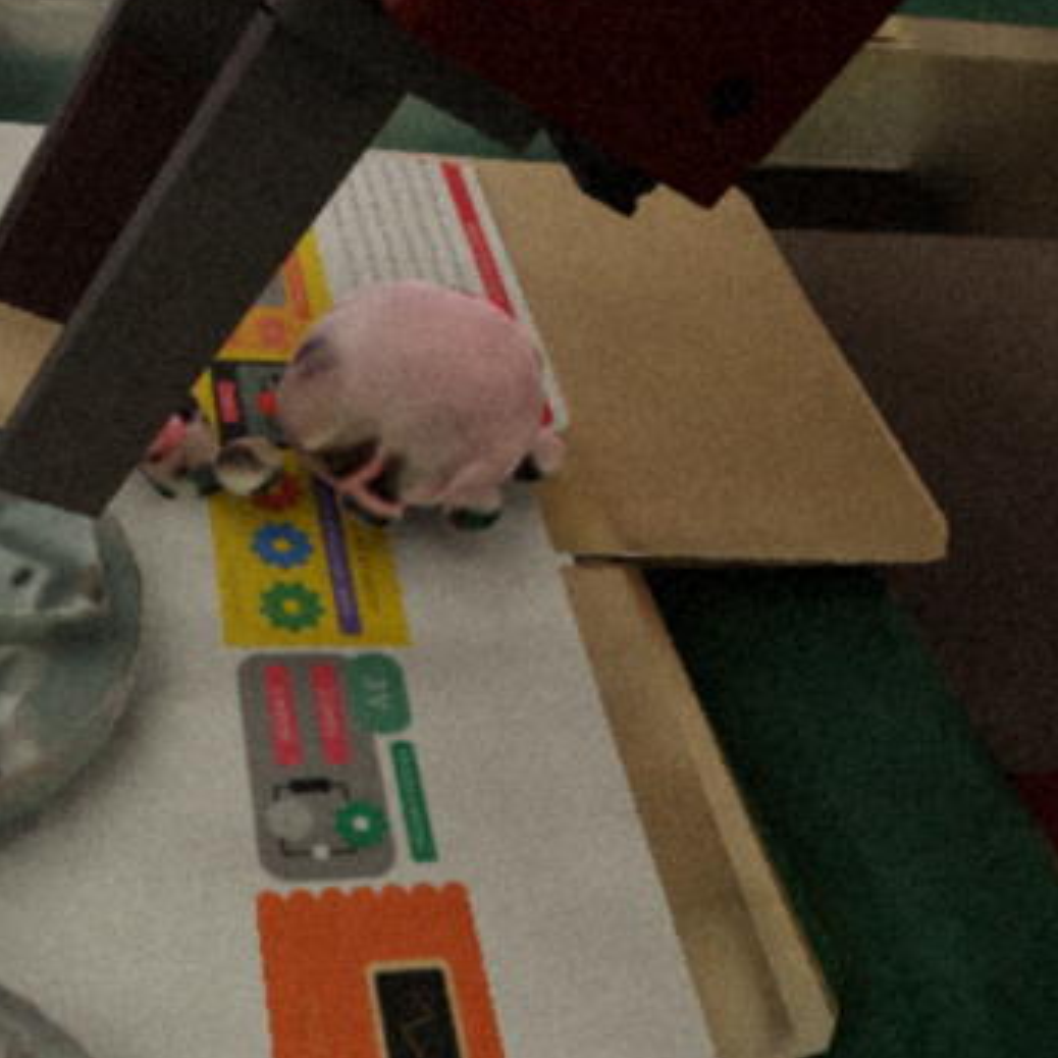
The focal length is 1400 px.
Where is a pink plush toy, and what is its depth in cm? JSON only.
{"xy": [353, 380], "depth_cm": 31.4}
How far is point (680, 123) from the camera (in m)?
0.137
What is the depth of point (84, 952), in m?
0.246
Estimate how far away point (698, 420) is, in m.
0.384
